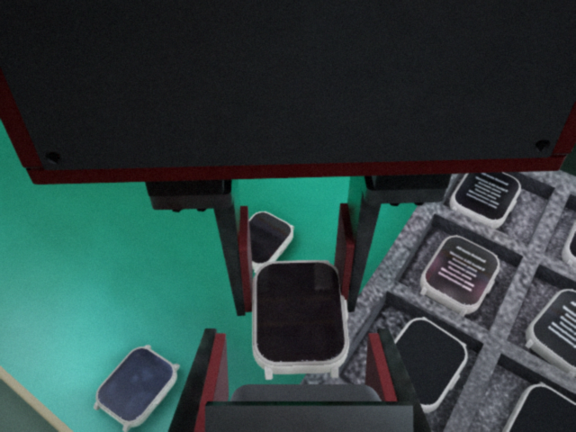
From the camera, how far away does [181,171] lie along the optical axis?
15.9 centimetres

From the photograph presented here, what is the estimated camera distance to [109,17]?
0.410ft

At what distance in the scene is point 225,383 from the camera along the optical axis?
163 mm

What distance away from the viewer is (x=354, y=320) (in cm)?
31.3

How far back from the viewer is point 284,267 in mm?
231

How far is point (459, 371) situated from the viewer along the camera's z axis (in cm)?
29.6

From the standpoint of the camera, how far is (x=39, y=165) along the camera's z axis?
0.156 metres

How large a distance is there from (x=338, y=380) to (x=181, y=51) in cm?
21.1

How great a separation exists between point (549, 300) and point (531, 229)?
0.055 m

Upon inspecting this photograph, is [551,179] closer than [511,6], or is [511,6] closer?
[511,6]

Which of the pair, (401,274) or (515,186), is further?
(515,186)

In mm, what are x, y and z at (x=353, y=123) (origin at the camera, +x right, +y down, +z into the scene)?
(18, -25, 149)

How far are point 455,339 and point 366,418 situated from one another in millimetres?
255

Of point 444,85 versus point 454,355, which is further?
point 454,355

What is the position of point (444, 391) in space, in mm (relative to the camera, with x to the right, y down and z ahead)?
(83, 93, 289)

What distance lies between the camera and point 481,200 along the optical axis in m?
0.369

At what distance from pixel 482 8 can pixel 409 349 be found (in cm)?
21.6
